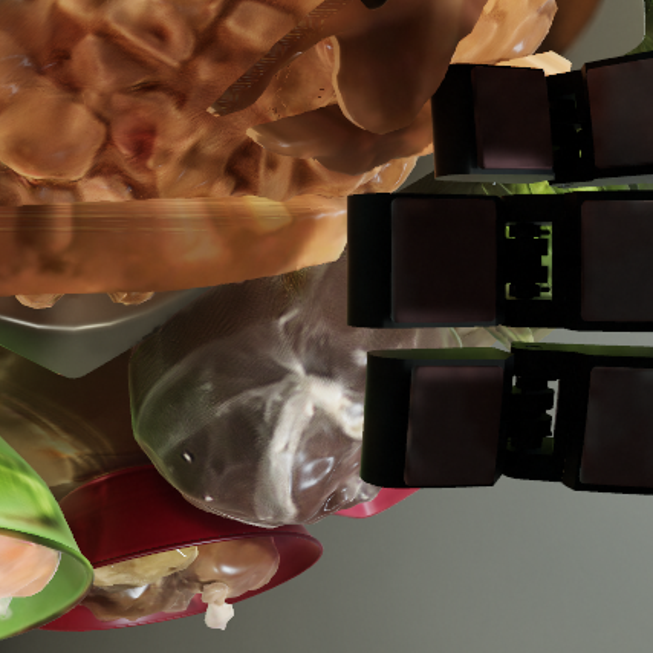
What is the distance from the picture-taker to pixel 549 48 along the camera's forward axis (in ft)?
0.760

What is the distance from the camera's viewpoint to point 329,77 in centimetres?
15.3

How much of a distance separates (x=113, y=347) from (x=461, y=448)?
0.689 feet

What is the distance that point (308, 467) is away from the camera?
0.791 ft

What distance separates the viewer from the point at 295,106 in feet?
0.481

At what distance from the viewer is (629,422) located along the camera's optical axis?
108 millimetres

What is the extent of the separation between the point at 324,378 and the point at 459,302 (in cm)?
12.8

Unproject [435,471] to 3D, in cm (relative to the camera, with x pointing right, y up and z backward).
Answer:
(2.1, -2.8, -11.4)

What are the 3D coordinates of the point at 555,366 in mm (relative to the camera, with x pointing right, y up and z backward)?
(48, -9, -120)

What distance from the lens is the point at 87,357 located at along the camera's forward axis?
278 millimetres

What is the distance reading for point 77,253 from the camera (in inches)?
5.52

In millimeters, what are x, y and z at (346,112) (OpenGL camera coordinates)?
(5, 47, -127)

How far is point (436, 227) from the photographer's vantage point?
0.368 ft

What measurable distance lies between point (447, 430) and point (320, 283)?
0.149 m

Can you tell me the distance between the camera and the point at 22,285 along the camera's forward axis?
0.463ft

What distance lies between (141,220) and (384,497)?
541 millimetres
